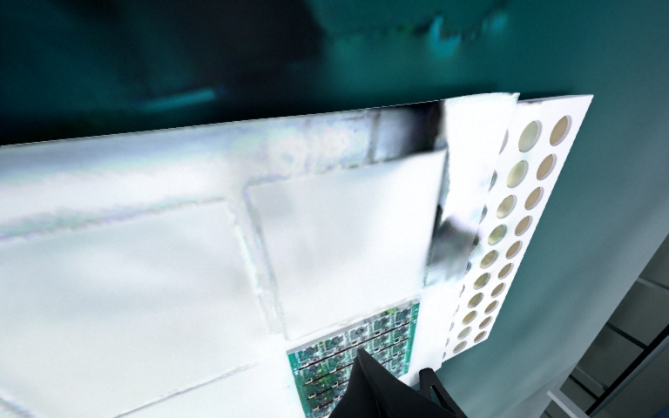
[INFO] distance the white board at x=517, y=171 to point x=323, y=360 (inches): 8.4
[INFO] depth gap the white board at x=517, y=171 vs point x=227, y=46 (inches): 3.1
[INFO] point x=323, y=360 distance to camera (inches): 6.7
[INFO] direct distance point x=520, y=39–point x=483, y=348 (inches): 16.4
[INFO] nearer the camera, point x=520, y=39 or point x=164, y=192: point x=164, y=192
